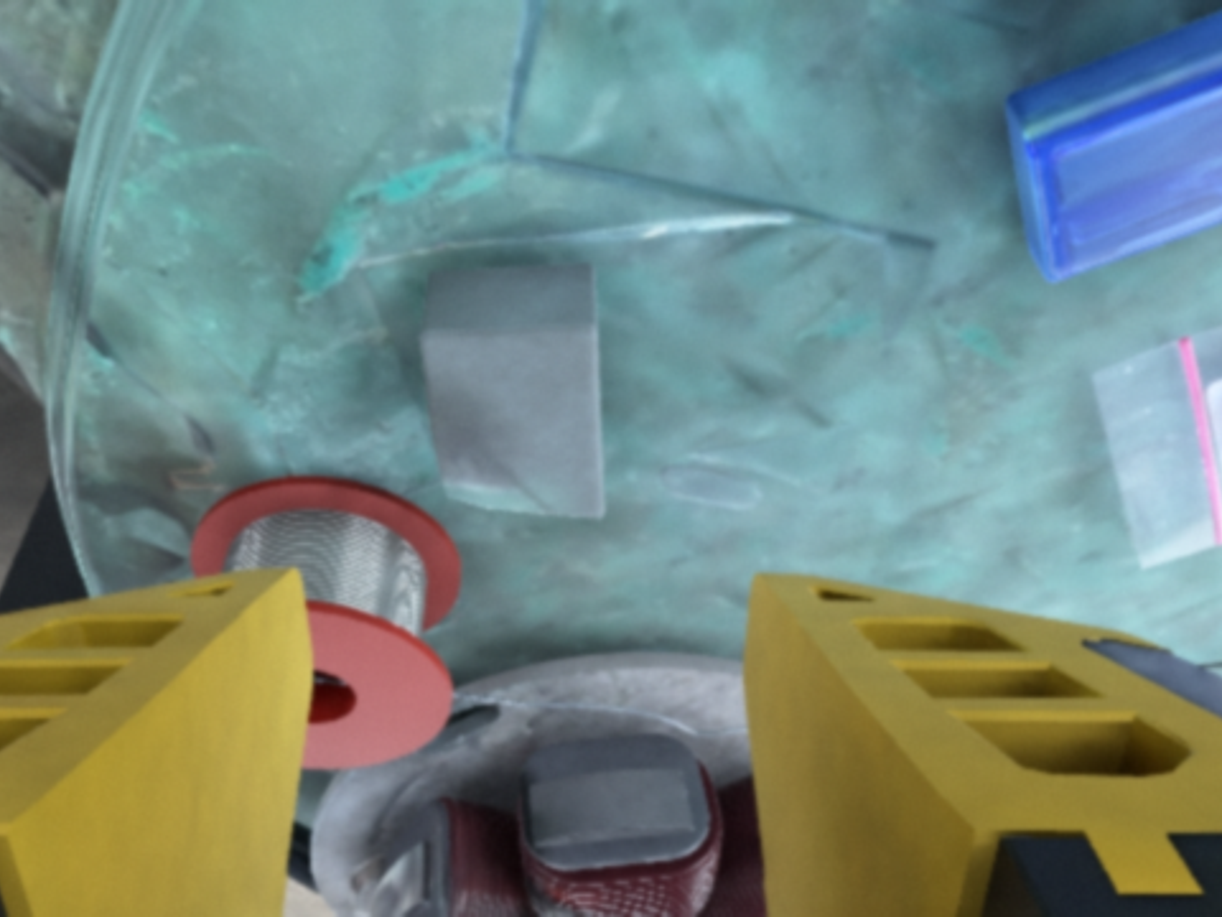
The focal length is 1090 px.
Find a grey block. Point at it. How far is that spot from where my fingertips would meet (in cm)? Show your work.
Where the fingertips would meet: at (526, 634), depth ~ 11.4 cm
Grey block: at (540, 385), depth ~ 14.1 cm
Ahead = object depth - fingertip depth = 14.1 - 11.4 = 2.7 cm
Right of the fingertips ~ 0.1 cm
Down from the fingertips ~ -2.8 cm
Distance = sqrt(ahead**2 + right**2 + down**2) = sqrt(2.7**2 + 0.1**2 + (-2.8)**2) = 3.9 cm
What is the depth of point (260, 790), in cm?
9.3
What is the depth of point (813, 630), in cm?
8.4
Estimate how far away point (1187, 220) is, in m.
0.129
